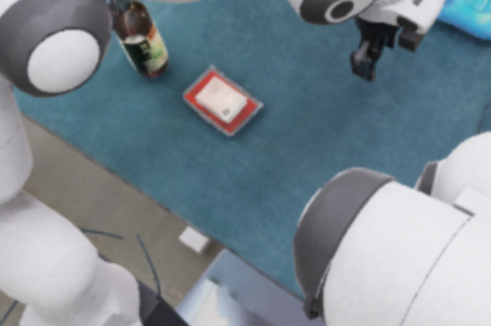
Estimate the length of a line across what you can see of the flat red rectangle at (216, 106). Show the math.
True size: about 8.6 cm
Edges: (206, 121), (235, 83)
Size in the image = sqrt((235 - 206)^2 + (121 - 83)^2) = 48 px
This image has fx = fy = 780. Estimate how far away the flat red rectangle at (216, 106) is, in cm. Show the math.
Distance = focal length * true size / size in the image = 780 * 8.6 / 48 = 139.8 cm
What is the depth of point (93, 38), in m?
0.689
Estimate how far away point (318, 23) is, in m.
0.978
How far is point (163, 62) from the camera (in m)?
1.390
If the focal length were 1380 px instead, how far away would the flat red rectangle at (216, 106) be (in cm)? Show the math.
Distance = focal length * true size / size in the image = 1380 * 8.6 / 48 = 247.2 cm
